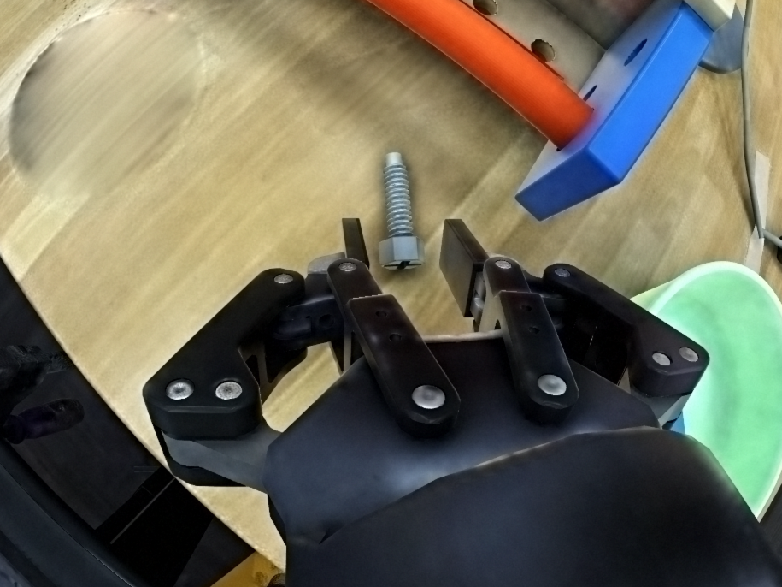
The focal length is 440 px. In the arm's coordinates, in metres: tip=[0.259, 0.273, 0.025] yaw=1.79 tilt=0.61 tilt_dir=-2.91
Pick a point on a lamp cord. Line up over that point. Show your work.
Lamp cord: at (748, 158)
Going straight down, the gripper lands at: (398, 243)
Error right in the image ≈ 0.250 m
Error up in the image ≈ 0.055 m
Image right, in the arm's axes = (cos(yaw), sin(yaw)) = (cos(1.79), sin(1.79)) = (-0.217, 0.976)
Image up, in the arm's axes = (-sin(yaw), cos(yaw)) = (-0.976, -0.217)
Move = error right × image right + error up × image up = 0.250 × (-0.217, 0.976) + 0.055 × (-0.976, -0.217) = (-0.108, 0.232) m
New position = tip + move = (0.259, 0.273) + (-0.108, 0.232) = (0.151, 0.505) m
Distance to move = √((-0.108)² + 0.232²) = 0.256 m
Lined up already (within 0.02 m)? 0.256 ≥ 0.02, so no
